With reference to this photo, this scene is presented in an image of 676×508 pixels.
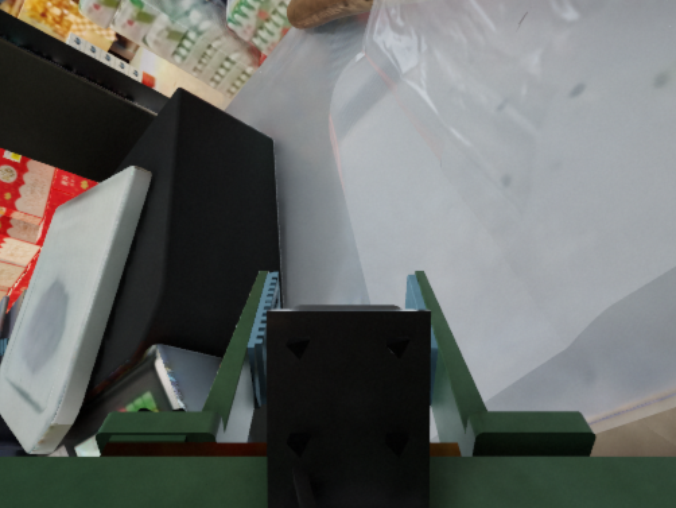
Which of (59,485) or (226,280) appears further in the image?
(226,280)

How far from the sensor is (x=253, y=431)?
41.0cm

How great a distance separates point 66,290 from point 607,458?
0.563 m

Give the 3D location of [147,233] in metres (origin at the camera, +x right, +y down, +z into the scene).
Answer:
(-0.182, -0.019, 0.449)

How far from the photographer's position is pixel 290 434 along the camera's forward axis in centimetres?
7.7

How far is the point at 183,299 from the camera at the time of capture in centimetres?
39.9

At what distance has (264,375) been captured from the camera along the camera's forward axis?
5.68 inches

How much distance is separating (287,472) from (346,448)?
11mm

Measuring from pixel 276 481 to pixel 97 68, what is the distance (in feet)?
1.998

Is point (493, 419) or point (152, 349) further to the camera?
point (152, 349)

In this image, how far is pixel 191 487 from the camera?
8.5 centimetres

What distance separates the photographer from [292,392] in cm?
7.7

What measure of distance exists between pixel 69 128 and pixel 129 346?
0.349m

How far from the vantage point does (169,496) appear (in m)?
0.084

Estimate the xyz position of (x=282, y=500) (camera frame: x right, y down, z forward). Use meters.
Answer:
(-0.009, 0.041, 0.078)

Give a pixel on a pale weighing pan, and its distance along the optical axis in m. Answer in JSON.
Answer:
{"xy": [41, 411], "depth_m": 0.450}

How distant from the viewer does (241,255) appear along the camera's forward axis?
465mm
